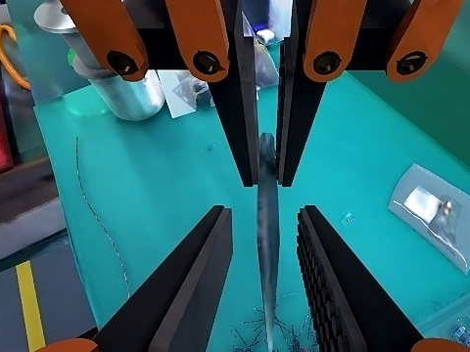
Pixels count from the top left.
Fingertips to the tweezers located at (x=264, y=217): how far (cm)? Answer in JSON.
Answer: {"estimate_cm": 0.9}
How far is pixel (x=280, y=323) from my fingertips (cm)? Answer in JSON.
Answer: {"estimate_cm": 10.7}
How far forward until the jaws are level with pixel (x=383, y=230) (cm)? Answer in JSON.
Answer: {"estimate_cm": 9.6}
Horizontal alignment with pixel (x=383, y=230) requires moving which way, left or right? Answer in JSON.
Answer: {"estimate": "right"}
how far till the fingertips are even with pixel (x=47, y=127)
I need it in cm. Answer in JSON.
Answer: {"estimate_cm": 16.5}
